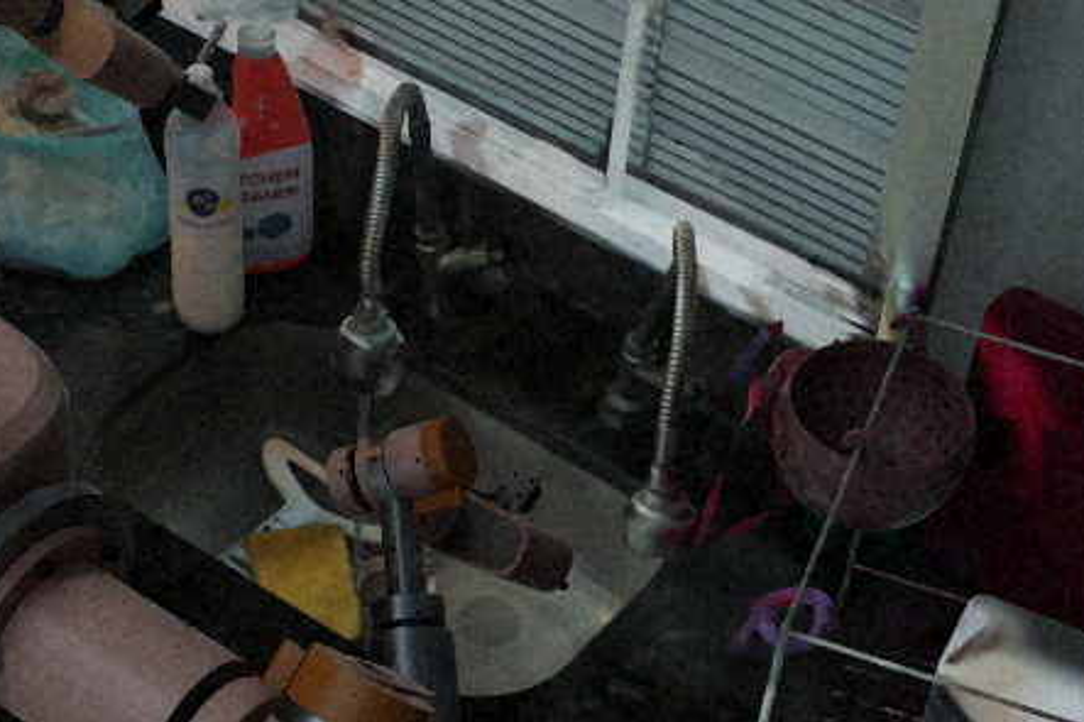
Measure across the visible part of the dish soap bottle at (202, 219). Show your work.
Real span ~ 6.1 cm
Edges: (169, 220), (242, 218)
Span in the image = sqrt((242 - 169)**2 + (220 - 218)**2) = 73 px
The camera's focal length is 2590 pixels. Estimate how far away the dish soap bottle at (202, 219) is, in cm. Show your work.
Distance = focal length * real span / span in the image = 2590 * 6.1 / 73 = 216.4 cm
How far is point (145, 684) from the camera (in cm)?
136.9
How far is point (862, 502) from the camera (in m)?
1.764
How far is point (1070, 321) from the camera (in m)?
1.898
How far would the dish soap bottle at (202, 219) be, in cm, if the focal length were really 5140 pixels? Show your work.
Distance = focal length * real span / span in the image = 5140 * 6.1 / 73 = 429.5 cm
